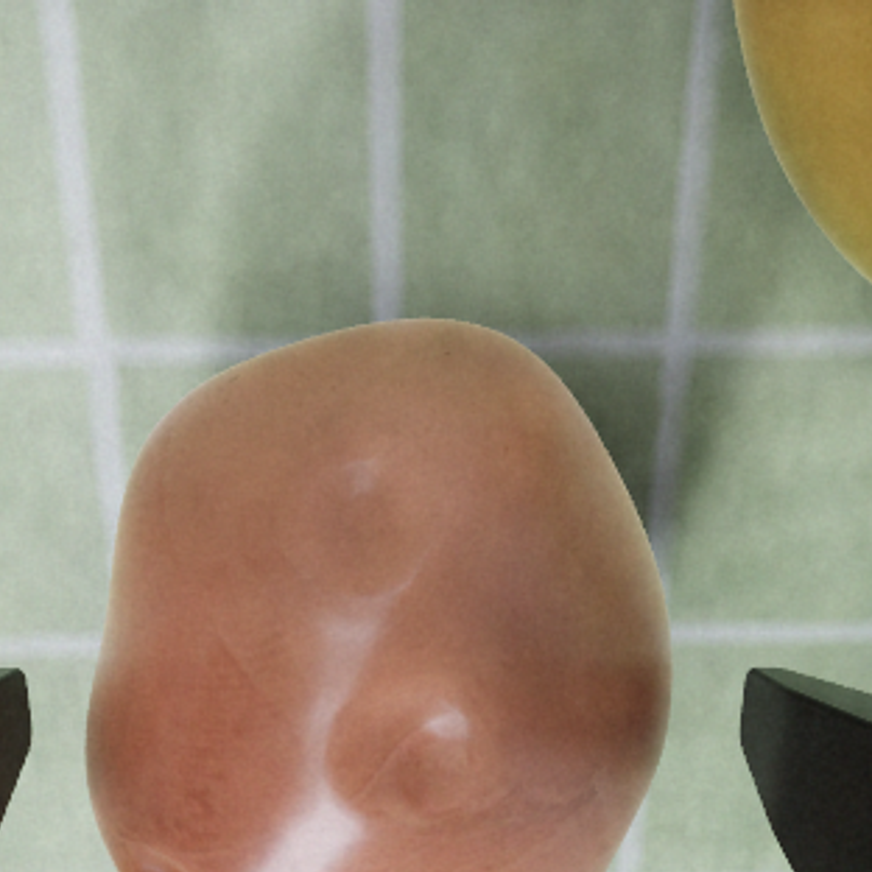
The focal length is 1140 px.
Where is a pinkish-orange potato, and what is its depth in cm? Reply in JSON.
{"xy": [465, 672], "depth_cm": 10.0}
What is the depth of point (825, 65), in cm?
9.9
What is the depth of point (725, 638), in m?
0.172
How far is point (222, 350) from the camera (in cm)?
15.2
